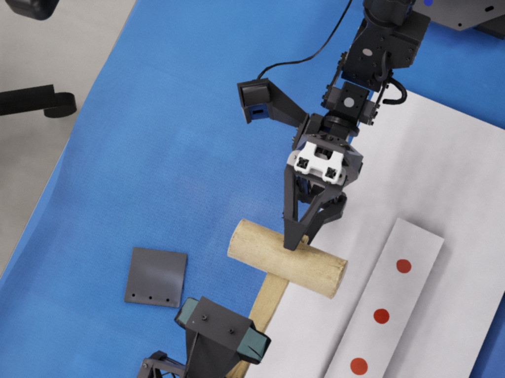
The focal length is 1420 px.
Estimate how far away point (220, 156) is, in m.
1.626
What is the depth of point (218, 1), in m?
1.680
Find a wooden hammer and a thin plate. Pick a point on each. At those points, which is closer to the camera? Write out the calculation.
Wooden hammer: pixel (312, 275), depth ~ 143.6 cm
Thin plate: pixel (154, 281), depth ~ 158.5 cm
Depths: 143.6 < 158.5
Answer: wooden hammer
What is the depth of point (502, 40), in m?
1.655
